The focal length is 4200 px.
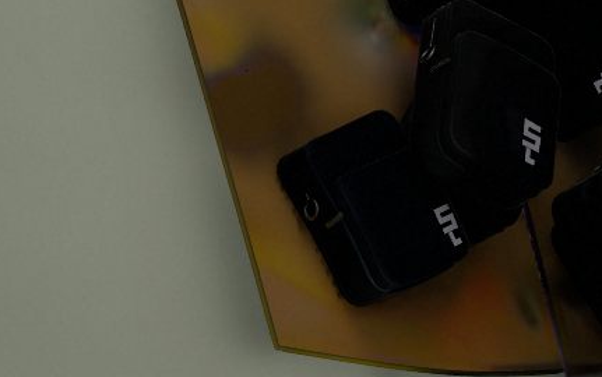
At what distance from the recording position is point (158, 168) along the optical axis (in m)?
3.843

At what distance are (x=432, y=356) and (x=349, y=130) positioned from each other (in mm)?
230

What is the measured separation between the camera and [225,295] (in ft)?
12.601

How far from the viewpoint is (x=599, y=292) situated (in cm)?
401.1

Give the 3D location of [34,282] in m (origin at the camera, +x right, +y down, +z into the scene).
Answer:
(-0.235, 0.083, 3.709)

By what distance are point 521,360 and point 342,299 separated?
217mm

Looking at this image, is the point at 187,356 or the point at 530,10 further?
the point at 530,10

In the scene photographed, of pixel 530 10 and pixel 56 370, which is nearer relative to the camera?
pixel 56 370

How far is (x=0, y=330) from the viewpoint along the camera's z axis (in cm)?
366.8

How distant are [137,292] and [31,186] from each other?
5.41 inches

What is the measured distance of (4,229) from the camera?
12.167 feet

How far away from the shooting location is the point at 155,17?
12.805 feet

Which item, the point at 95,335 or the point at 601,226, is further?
the point at 601,226

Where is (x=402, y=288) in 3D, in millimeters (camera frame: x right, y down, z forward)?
(95, 93, 3907)

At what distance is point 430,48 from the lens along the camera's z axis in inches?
156.49

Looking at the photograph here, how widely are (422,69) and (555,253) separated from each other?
0.858 ft

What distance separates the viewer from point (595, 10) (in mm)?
4159
